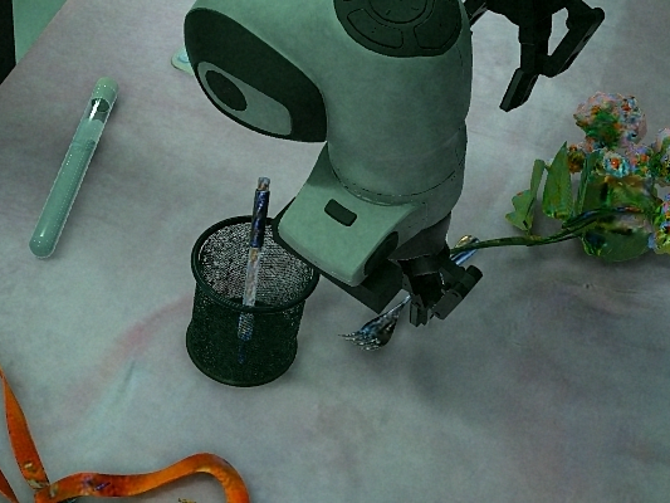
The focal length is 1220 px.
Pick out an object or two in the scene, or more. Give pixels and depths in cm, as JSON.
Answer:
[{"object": "artificial flower bouquet", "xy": [611, 226], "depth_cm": 101.3}, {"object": "black mesh holder", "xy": [211, 353], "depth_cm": 91.2}, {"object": "orange lanyard", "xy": [35, 470], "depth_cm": 82.4}, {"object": "fork", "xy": [375, 332], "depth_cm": 95.1}, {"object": "slender cylinder", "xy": [42, 248], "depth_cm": 94.3}]

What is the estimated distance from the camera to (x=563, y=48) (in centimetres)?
92.2

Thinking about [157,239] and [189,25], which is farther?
[157,239]

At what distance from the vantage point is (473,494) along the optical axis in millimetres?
865

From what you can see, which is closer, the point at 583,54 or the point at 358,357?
the point at 358,357

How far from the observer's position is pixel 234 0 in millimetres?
705

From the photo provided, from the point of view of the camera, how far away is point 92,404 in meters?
0.871

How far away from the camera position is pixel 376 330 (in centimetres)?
95.3

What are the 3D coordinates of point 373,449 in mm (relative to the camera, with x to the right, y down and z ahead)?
(28, 143, 879)

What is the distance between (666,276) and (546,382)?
17.0cm

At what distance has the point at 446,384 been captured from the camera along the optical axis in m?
0.929

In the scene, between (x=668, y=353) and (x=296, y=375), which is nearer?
(x=296, y=375)

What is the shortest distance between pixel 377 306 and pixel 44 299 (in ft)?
0.953

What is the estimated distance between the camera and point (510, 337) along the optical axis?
3.185 ft

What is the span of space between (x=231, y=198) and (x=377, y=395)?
0.748 ft

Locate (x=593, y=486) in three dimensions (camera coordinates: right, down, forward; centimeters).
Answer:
(18.7, 16.9, 88.4)

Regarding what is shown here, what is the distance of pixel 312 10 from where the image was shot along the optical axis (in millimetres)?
672

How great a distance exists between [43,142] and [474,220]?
378 mm
